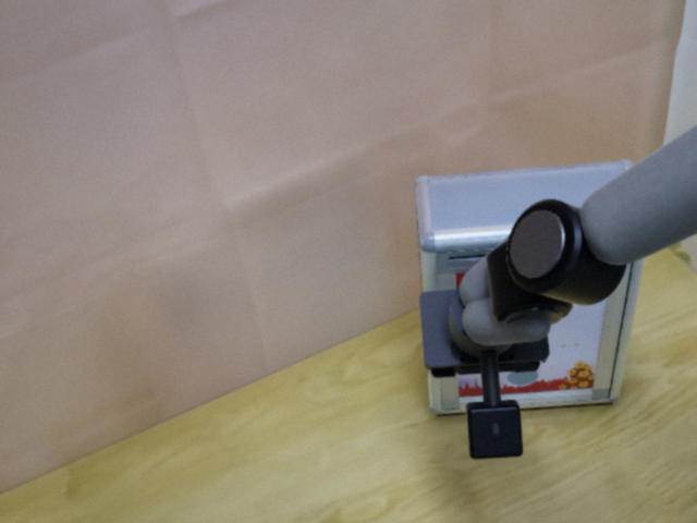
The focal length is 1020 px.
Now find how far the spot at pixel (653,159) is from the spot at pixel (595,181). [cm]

Roughly 26.9cm in a straight line.

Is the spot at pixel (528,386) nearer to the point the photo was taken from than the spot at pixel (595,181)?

Nope.

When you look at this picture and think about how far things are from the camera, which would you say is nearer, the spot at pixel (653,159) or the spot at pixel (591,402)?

The spot at pixel (653,159), it seems.

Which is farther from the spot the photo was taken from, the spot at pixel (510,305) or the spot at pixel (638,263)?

Probably the spot at pixel (638,263).

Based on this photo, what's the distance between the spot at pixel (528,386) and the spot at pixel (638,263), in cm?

It comes to 20.3cm.

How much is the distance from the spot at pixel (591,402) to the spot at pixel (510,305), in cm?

approx 37.4cm

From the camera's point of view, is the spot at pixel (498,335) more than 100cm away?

Nope.

